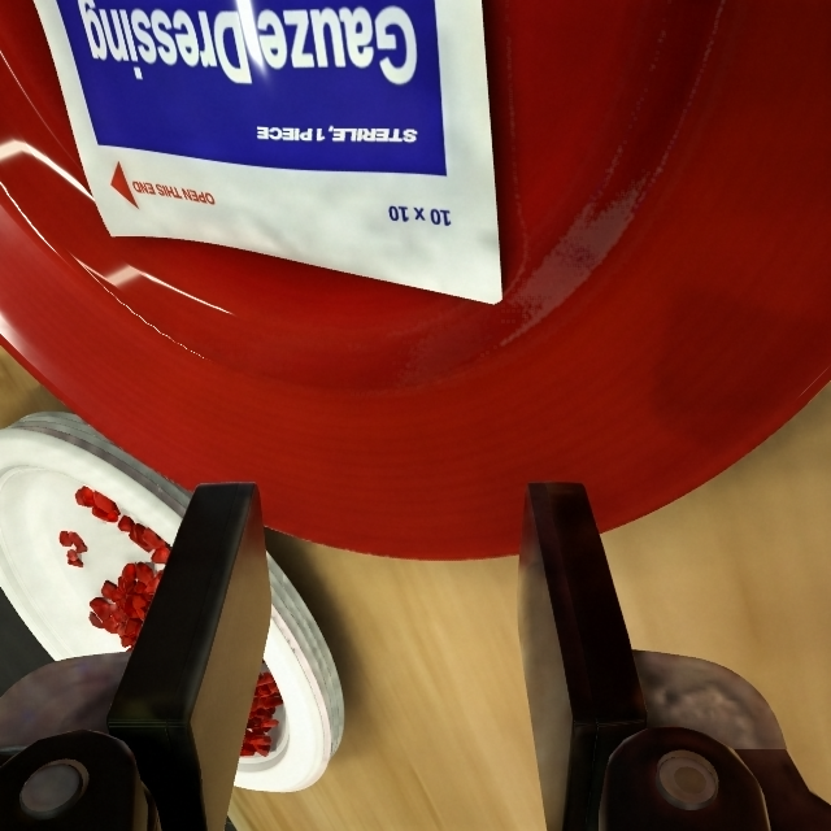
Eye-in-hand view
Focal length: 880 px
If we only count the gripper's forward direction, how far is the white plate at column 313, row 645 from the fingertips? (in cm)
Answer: about 9.6 centimeters
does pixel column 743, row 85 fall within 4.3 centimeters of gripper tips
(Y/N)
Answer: N
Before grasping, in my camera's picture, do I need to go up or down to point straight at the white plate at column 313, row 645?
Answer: down
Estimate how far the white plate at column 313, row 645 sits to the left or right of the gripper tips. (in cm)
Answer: left 2.6 centimeters
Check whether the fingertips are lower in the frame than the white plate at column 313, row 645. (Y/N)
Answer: N
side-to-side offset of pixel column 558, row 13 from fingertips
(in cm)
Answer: right 2.5 centimeters
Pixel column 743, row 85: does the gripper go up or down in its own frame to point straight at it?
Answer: up
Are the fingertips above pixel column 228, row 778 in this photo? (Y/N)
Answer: Y
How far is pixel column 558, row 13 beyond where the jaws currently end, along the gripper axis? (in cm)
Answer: about 5.9 centimeters
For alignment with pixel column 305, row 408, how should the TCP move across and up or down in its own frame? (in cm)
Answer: left 2.1 centimeters, then down 2.8 centimeters
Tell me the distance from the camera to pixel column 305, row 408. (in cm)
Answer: about 19.4 centimeters
